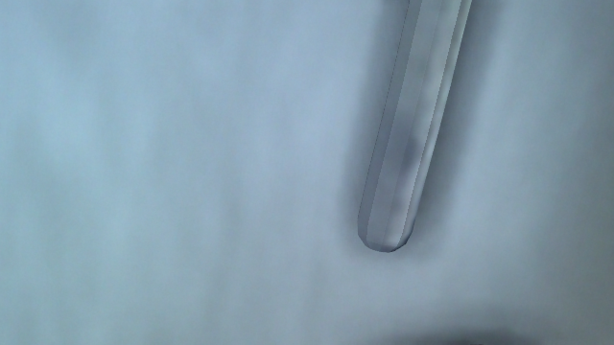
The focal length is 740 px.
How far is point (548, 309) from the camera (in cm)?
16.0
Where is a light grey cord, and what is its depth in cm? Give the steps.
Location: (405, 127)
Edge pixels: (382, 115), (439, 129)
Size in the image = √((439 − 382)² + (129 − 115)²) = 59 px
Physical size ≈ 1.2 cm
Depth = focal length × physical size ÷ size in the image = 740 × 1.2 ÷ 59 = 15.1 cm
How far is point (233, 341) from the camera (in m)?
0.176
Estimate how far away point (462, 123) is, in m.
0.157
